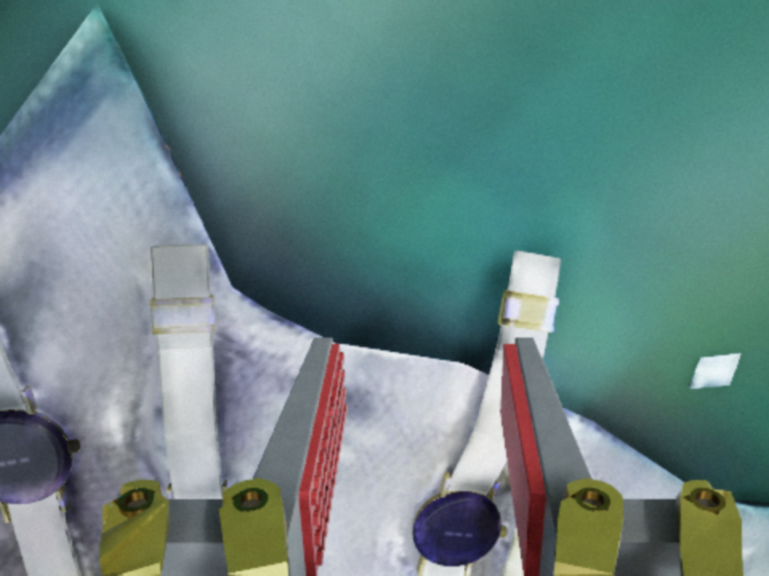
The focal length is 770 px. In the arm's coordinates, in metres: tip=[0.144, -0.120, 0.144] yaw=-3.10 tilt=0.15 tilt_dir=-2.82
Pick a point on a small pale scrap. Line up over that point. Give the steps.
Small pale scrap: at (704, 376)
Spot straight below the gripper: (388, 254)
Gap right in the picture: about 0.129 m
Gap up in the picture: about -0.060 m
Picture right, in the arm's axes = (cos(yaw), sin(yaw)) = (cos(-3.10), sin(-3.10)) = (-0.999, -0.042)
Picture up, in the arm's axes = (-sin(yaw), cos(yaw)) = (0.042, -0.999)
Move = gap right * picture right + gap up * picture up = 0.129 * (-0.999, -0.042) + (-0.060) * (0.042, -0.999) = (-0.131, 0.055) m
Goal = tip + move = (0.144, -0.120) + (-0.131, 0.055) = (0.013, -0.065) m
Distance to move = sqrt((-0.131)^2 + 0.055^2) = 0.142 m
Already lined up (within 0.02 m)? 0.142 >= 0.02, so no
